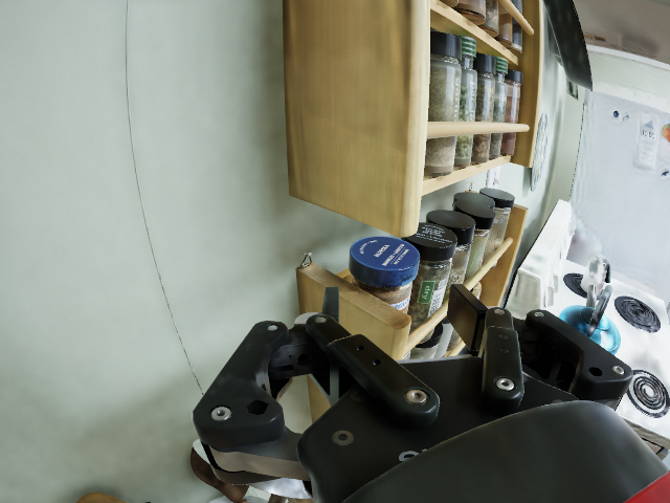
<question>Depth check: is the point at [255, 446] in front of the point at [302, 331] from the camera's point of view? Return a boolean.</question>
<answer>true</answer>
<question>Any idea how far the point at [319, 281] is from the point at [200, 95]? Tell me briefly.</question>
<answer>Roughly 14.6 cm in a straight line.</answer>
<question>The point at [319, 281] or the point at [410, 413]: which one is farther away from the camera? Answer in a sentence.</question>
<answer>It's the point at [319, 281].</answer>
<question>Estimate the camera's range to the point at [200, 95]. Answer in a sentence.</question>
<answer>I'd say 14.3 cm.</answer>
